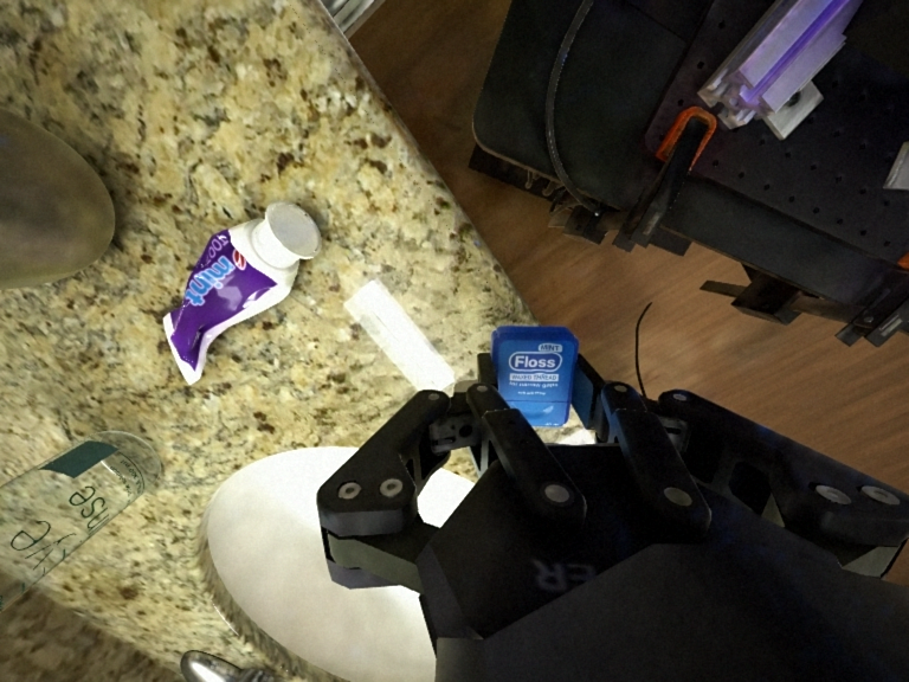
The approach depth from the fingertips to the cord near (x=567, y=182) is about 15.2 centimeters.
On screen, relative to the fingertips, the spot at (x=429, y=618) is lower.
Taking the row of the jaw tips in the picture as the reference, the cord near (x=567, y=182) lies above it.
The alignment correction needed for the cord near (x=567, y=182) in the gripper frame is 5.4 centimeters right and 10.5 centimeters up.
